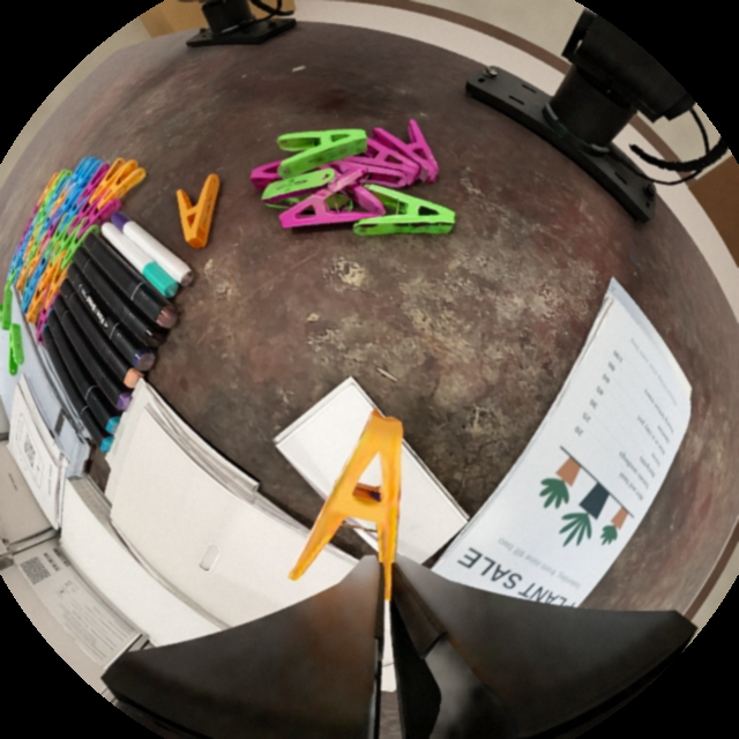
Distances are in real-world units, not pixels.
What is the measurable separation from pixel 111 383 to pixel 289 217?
0.158 m

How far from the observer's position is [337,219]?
0.145 m

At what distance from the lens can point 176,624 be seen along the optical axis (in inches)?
4.78

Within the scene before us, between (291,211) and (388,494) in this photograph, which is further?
(291,211)

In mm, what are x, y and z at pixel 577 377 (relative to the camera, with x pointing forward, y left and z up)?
(143, -124, -4)

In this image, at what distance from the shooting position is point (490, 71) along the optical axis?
140 millimetres

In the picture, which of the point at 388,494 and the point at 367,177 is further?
the point at 367,177

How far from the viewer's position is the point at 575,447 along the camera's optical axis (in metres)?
0.140

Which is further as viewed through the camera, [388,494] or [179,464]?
[179,464]

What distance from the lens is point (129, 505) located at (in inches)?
5.38

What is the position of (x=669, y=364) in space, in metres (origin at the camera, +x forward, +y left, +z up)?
(0.146, -0.242, 0.004)

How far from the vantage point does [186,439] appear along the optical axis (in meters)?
0.145

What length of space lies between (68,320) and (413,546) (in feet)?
0.989

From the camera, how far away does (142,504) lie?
137 mm

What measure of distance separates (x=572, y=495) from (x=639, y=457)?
69 mm

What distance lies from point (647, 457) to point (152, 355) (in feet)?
1.151

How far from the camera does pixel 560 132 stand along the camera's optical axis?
14.0 cm
